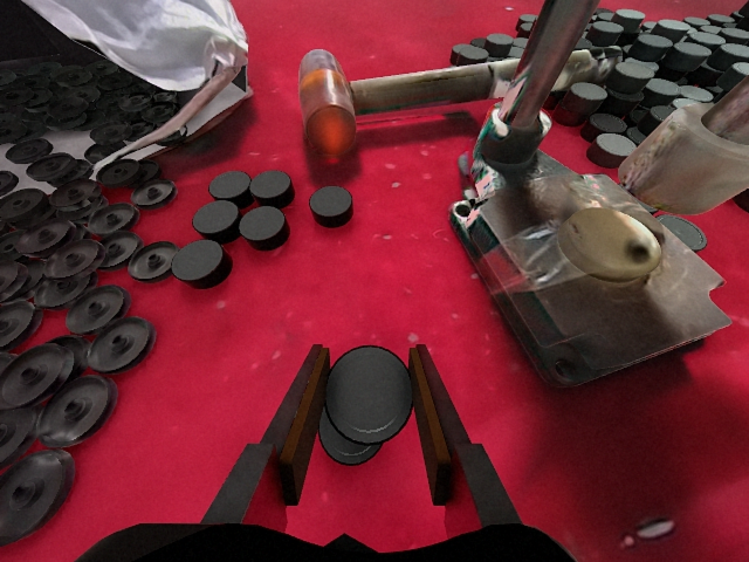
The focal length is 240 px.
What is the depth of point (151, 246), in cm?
18.0
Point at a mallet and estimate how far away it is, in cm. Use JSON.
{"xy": [332, 107], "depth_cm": 19.7}
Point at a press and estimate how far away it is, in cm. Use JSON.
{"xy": [548, 273], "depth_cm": 13.8}
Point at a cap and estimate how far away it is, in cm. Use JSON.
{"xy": [693, 52], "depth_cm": 25.3}
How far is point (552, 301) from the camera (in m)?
0.13
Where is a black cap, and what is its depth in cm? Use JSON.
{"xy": [354, 410], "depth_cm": 8.7}
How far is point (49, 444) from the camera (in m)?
0.12
